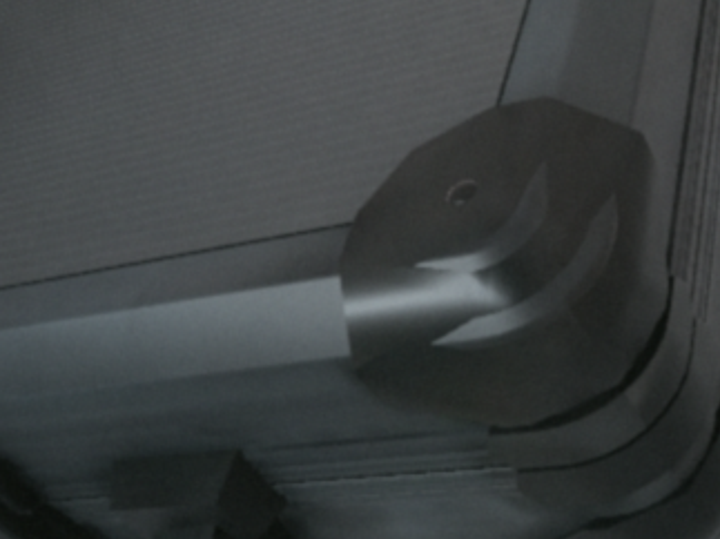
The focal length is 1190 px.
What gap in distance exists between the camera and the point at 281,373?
0.221 metres

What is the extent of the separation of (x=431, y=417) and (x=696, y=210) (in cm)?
7.0

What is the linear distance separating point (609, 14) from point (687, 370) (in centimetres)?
7.2

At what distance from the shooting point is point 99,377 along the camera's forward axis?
0.244 metres

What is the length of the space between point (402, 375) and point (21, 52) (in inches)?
8.12

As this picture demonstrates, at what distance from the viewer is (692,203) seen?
23.8 cm

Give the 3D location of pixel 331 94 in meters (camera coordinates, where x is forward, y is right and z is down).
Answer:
(0.256, -0.006, -0.038)

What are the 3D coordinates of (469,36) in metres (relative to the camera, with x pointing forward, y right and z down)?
(0.244, 0.023, -0.048)

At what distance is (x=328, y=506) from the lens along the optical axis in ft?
0.843

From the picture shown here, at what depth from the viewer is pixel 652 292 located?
0.206 metres

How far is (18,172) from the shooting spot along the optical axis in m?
0.306

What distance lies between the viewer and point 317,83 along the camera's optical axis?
10.34 inches

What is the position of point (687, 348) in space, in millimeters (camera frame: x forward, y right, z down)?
(217, 61, 15)

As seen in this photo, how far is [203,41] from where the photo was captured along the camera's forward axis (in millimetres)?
306

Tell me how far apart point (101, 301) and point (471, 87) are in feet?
0.279

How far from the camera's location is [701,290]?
0.769 feet
